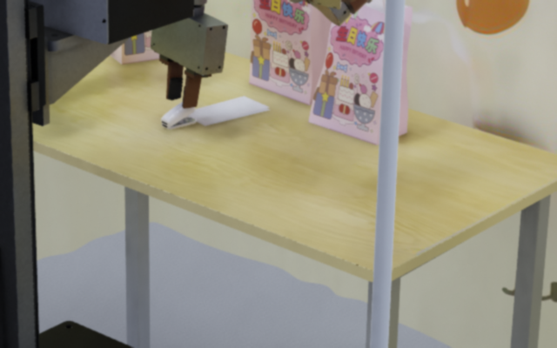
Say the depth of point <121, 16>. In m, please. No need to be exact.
2.5 m
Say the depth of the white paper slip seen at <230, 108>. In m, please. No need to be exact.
3.1 m
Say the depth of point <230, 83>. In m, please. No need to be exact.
3.2 m
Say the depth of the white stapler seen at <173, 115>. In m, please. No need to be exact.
3.0 m
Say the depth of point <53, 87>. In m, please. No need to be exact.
2.5 m
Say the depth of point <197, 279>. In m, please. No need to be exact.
4.2 m
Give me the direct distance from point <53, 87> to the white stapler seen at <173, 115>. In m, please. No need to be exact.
0.5 m
